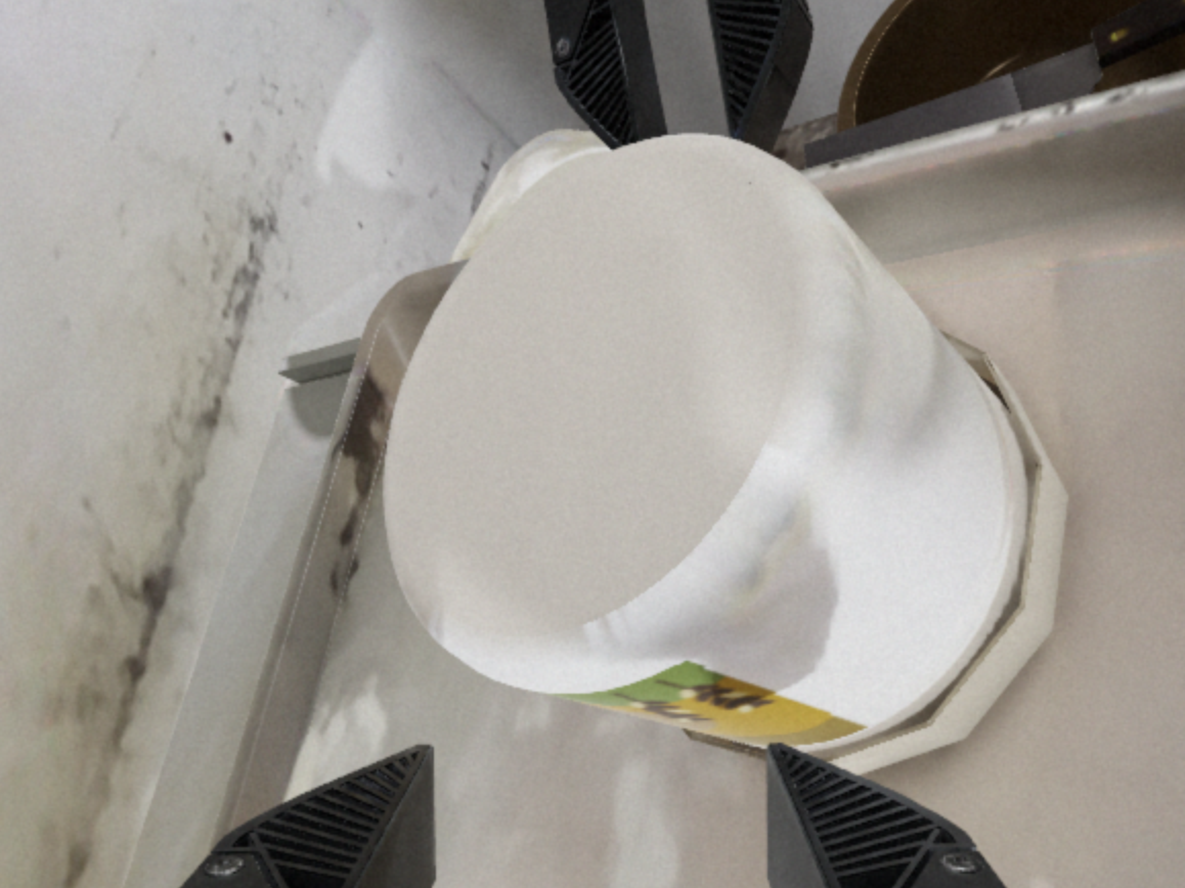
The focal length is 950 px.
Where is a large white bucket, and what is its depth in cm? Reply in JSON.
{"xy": [707, 561], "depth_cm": 18.6}
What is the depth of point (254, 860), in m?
0.138
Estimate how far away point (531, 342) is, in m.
0.245
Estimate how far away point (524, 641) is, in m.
0.207
